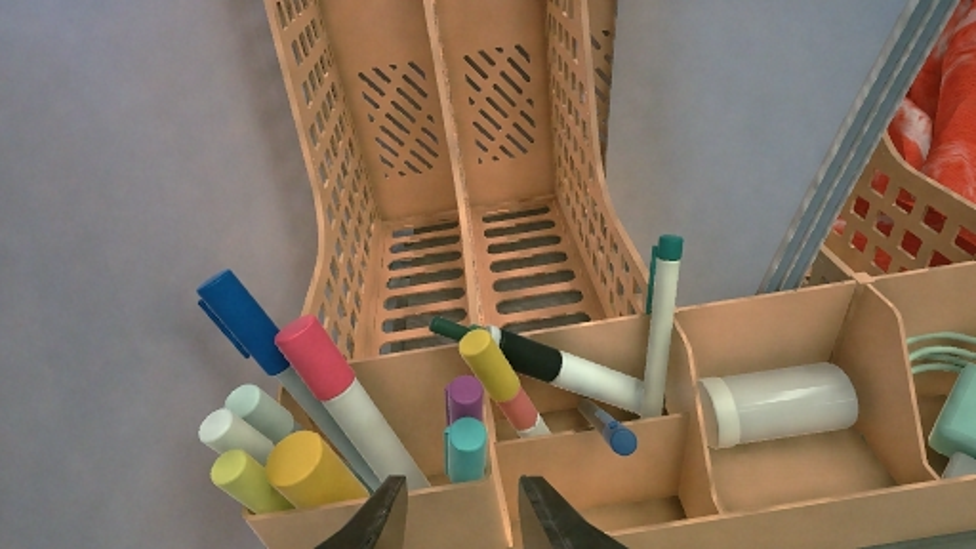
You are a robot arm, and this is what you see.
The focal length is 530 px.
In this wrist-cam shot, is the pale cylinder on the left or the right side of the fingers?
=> right
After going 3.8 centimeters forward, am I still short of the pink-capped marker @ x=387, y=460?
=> yes
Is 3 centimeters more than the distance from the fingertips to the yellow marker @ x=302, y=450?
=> no
